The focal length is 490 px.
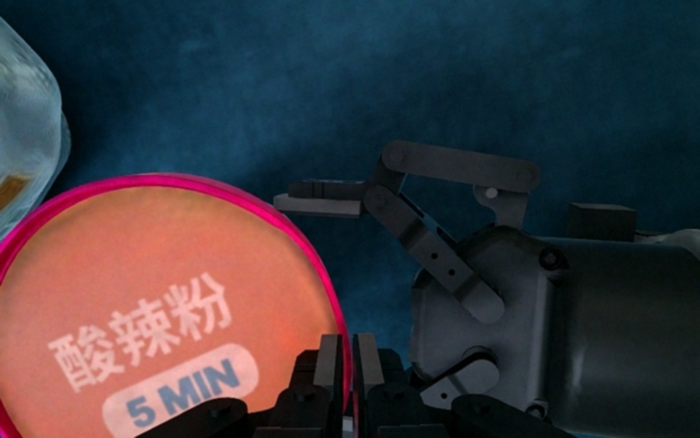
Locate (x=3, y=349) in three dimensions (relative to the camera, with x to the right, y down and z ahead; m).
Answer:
(-0.111, 0.042, 0.156)

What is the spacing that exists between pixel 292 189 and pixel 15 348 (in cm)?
10.9

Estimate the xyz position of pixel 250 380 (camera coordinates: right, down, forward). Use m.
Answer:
(-0.033, 0.053, 0.160)

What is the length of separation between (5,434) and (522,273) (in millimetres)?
185

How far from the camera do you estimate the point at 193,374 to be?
159mm

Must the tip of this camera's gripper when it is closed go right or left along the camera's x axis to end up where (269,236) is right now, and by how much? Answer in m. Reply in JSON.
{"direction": "left", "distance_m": 0.025}

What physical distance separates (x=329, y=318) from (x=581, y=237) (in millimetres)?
148

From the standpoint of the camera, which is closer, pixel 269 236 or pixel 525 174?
pixel 269 236

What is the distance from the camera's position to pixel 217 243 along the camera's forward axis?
15.3cm

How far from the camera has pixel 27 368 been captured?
0.157m

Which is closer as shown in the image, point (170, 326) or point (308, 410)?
point (308, 410)

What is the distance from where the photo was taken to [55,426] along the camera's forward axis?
160 millimetres

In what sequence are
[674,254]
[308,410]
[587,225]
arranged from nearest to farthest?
[308,410], [674,254], [587,225]

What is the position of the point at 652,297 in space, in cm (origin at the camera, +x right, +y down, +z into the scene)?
(10.1, 2.6, 16.3)

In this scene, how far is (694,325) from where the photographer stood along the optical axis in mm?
157

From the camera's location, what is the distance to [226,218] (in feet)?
0.499

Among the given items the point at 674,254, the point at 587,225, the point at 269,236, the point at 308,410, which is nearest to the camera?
the point at 308,410

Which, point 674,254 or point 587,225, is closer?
point 674,254

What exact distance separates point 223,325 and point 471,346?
98mm

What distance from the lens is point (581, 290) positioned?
0.167 m

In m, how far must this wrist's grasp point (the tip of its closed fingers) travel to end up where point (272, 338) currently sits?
0.027

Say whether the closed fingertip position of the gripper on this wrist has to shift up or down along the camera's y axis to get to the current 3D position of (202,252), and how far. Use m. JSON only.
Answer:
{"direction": "up", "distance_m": 0.037}

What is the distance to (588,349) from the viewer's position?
161 millimetres

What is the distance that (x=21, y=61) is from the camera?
21.5 cm

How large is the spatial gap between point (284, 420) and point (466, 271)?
4.06 inches

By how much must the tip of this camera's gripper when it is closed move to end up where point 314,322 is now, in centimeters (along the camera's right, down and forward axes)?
(-1.1, -1.4, 0.8)

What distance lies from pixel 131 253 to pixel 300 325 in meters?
0.058
